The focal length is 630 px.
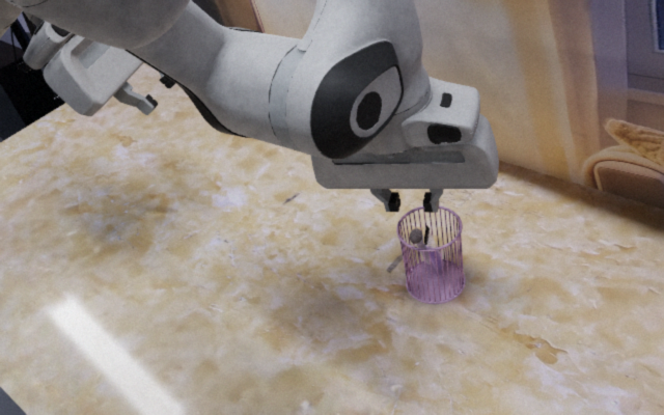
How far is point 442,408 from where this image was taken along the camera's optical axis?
689 millimetres

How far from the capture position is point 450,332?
76.1 centimetres

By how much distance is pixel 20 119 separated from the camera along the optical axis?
2006 mm

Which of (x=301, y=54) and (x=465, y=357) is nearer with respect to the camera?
(x=301, y=54)

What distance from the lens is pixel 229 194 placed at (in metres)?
1.05

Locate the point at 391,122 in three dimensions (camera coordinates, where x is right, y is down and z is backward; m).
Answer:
(0.056, -0.080, -0.596)

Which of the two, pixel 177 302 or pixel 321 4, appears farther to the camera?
pixel 177 302

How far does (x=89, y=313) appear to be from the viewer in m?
0.90

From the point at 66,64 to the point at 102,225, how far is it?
41.0 cm

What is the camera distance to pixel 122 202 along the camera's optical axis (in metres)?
1.09

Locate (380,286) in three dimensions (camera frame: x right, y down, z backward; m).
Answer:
(0.064, 0.105, -0.836)

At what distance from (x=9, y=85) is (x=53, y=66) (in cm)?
140.8

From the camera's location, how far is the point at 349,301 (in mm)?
827

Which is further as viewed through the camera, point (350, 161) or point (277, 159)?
point (277, 159)

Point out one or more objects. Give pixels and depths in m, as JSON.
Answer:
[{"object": "pink ribbed holder", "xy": [453, 281], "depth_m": 0.780}]

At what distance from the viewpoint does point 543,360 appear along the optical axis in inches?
27.96

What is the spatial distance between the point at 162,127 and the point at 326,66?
0.83 metres

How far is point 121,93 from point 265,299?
323 millimetres
